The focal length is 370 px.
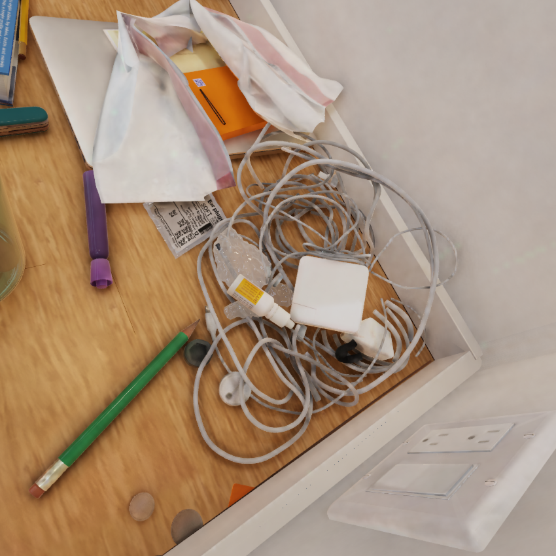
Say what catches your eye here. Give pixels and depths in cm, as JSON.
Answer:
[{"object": "silver laptop", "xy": [86, 49], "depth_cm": 41.7}, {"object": "teal pocket knife", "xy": [29, 116], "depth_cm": 35.2}, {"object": "white power adapter", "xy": [316, 284], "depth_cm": 38.3}, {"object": "green pencil", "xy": [167, 355], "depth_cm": 32.5}, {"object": "small glue bottle", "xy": [260, 303], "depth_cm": 35.6}]

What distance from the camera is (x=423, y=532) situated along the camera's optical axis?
0.582 ft

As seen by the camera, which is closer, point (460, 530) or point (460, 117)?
point (460, 530)

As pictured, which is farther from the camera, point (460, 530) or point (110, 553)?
point (110, 553)

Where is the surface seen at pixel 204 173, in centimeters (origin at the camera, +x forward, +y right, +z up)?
(39.5, -8.0, 11.3)

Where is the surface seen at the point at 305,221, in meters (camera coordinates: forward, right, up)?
(0.477, 0.036, 0.074)

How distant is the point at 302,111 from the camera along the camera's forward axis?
444 millimetres

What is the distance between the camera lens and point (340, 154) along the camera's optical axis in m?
0.505

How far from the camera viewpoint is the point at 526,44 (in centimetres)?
32.5

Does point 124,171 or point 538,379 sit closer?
point 538,379

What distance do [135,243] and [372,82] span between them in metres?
0.344

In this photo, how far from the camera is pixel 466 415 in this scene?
0.307 m

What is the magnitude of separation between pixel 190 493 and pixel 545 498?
24.7 centimetres

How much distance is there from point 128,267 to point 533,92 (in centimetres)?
40.5

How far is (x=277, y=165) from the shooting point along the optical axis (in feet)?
1.632

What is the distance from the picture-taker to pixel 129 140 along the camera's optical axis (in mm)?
379

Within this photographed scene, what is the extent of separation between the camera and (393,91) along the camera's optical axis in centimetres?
43.6

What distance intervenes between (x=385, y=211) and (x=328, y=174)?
9.8 centimetres
